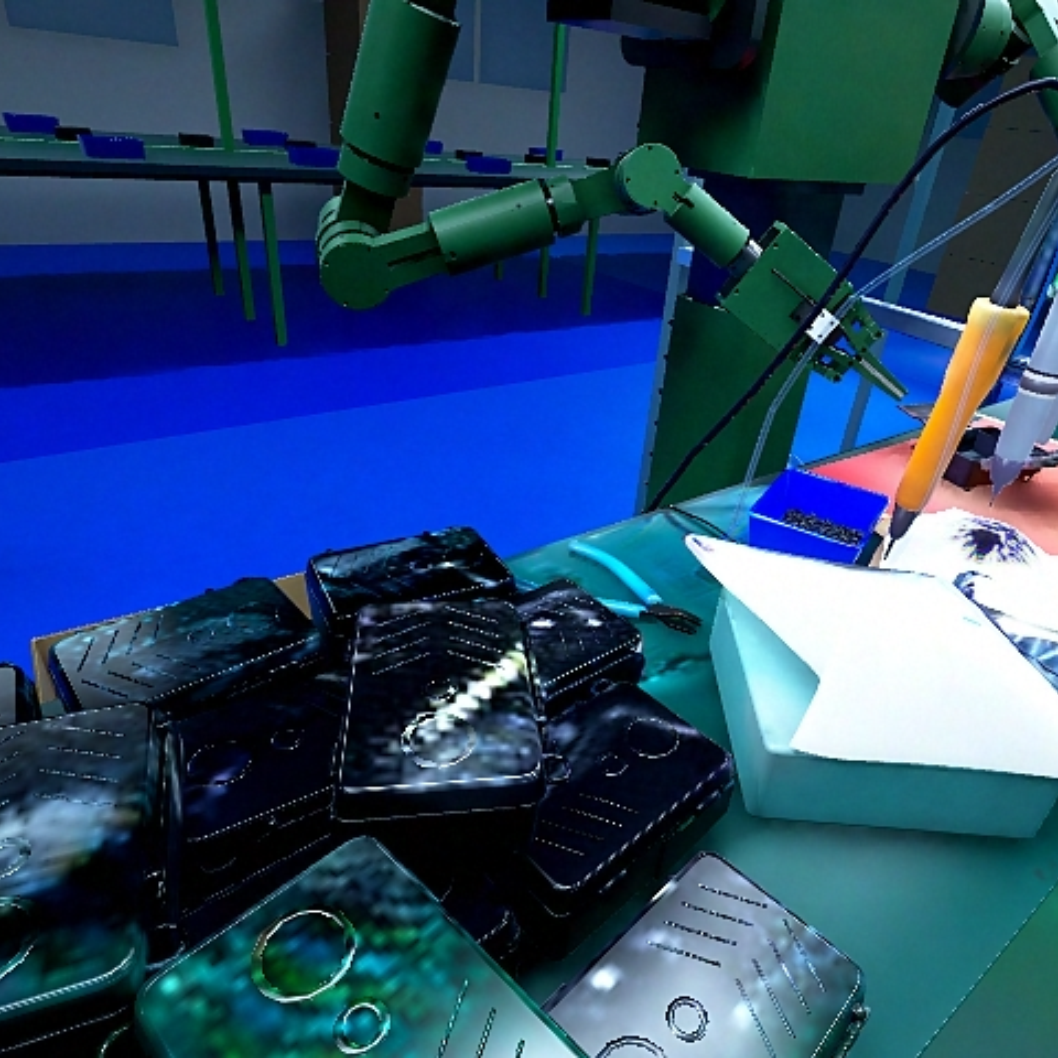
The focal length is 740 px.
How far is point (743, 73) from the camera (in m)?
0.719
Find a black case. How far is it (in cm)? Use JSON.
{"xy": [457, 666], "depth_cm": 32.6}
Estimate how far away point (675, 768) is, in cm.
35.5
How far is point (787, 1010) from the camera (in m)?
0.262
